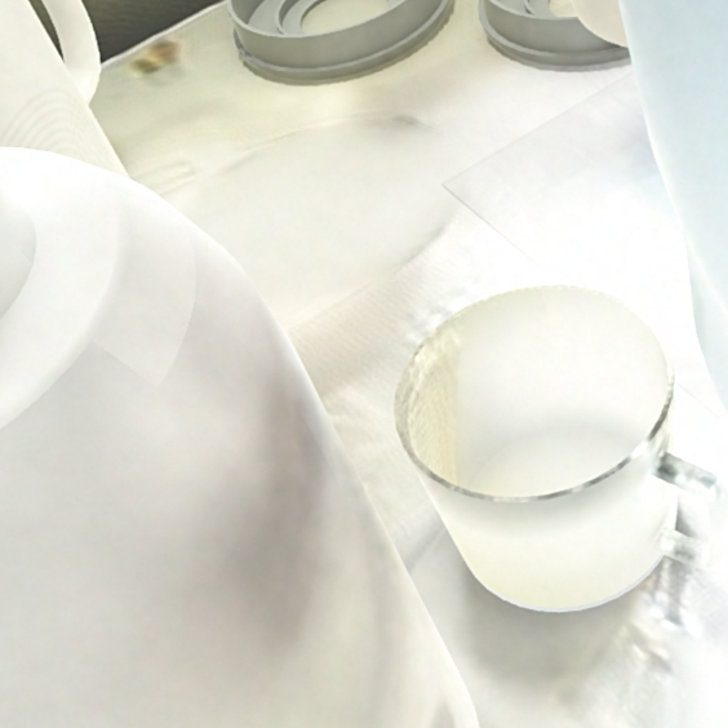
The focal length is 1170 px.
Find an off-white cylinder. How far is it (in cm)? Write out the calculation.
Pixel: (568, 368)
Edge pixels: (493, 294), (618, 596)
Apparent span = √((618 − 493)² + (596 − 294)²) = 327 px
Physical span ≈ 11.1 cm
Distance = focal length × physical span ÷ apparent span = 1170 × 11.1 ÷ 327 = 39.7 cm
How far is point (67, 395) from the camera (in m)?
0.194
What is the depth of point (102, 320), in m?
0.201
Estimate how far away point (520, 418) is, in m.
0.444
